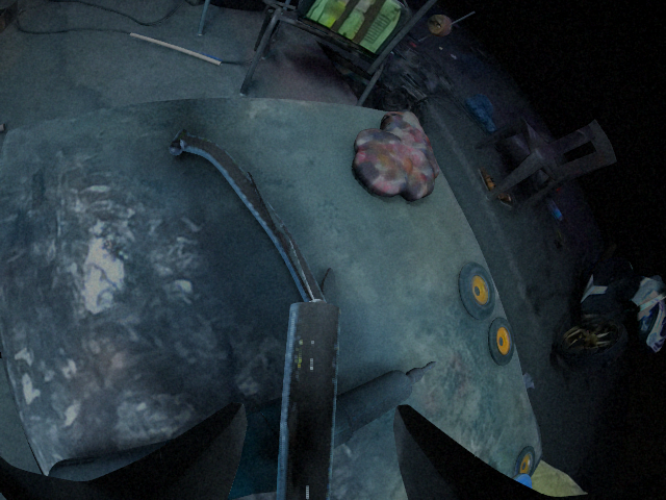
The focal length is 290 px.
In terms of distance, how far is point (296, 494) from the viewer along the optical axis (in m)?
0.090

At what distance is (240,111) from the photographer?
331mm

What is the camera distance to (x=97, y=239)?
0.205m

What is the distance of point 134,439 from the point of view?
0.169 meters

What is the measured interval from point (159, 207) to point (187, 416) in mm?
191

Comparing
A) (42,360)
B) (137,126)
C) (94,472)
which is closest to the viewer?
(94,472)

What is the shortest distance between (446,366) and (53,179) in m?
0.511

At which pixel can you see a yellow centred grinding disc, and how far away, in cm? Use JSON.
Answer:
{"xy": [466, 276], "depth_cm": 41.8}

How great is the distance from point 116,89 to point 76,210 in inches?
29.31

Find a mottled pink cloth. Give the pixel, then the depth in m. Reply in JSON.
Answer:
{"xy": [404, 168], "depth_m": 0.381}

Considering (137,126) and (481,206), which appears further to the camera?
(481,206)

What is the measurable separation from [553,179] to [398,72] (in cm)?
114.6

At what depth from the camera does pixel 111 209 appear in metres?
0.219

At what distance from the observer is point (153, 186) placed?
9.71 inches

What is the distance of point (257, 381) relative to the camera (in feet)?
0.789

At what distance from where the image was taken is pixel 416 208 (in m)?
0.429

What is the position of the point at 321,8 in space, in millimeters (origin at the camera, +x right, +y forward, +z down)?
(-34, 635, -683)

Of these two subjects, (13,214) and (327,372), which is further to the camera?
(13,214)

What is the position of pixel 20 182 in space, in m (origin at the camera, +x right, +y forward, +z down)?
(-0.313, 0.167, -0.067)
